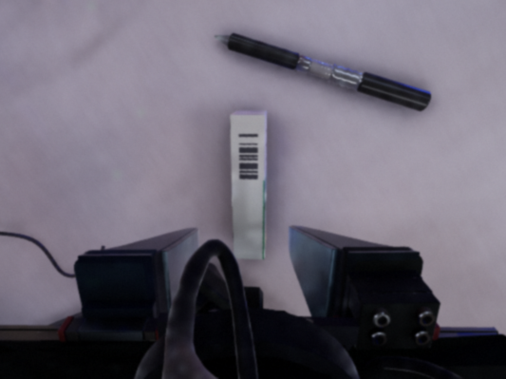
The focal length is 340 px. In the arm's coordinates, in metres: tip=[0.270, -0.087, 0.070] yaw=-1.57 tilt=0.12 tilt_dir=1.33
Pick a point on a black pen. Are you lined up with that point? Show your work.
Black pen: at (271, 54)
Going straight down, the gripper lands at: (247, 219)
Error right in the image ≈ 0.011 m
Error up in the image ≈ 0.096 m
Image right, in the arm's axes = (cos(yaw), sin(yaw)) = (cos(-1.57), sin(-1.57)) = (0.001, -1.000)
Image up, in the arm's axes = (-sin(yaw), cos(yaw)) = (1.000, 0.001)
Move = error right · image right + error up · image up = 0.011 · (0.001, -1.000) + 0.096 · (1.000, 0.001) = (0.096, -0.011) m
New position = tip + move = (0.270, -0.087) + (0.096, -0.011) = (0.366, -0.098) m
Distance to move = √(0.096² + (-0.011)²) = 0.097 m
Lined up (within 0.02 m)? 0.097 ≥ 0.02, so no
